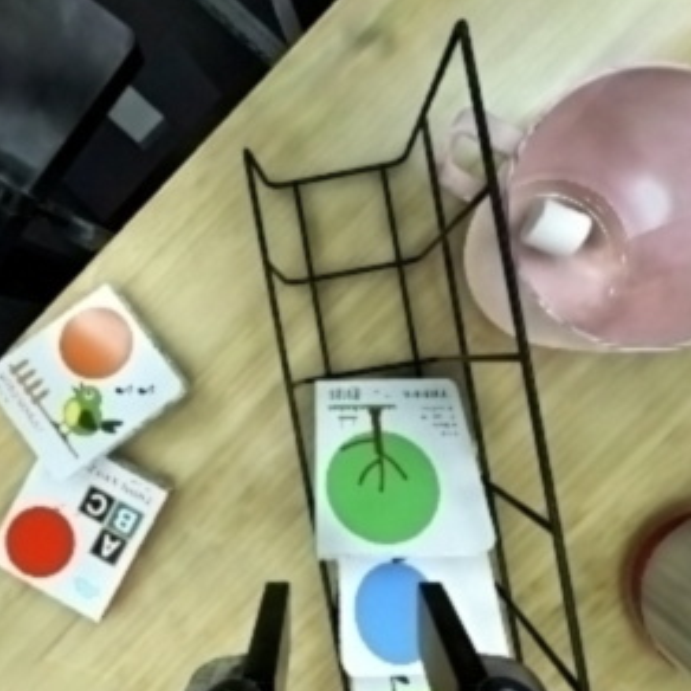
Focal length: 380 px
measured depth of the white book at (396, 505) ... 19.4 centimeters
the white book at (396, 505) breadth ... 9.0 centimeters
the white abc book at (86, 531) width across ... 9.1 centimeters
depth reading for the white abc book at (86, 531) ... 25.1 centimeters
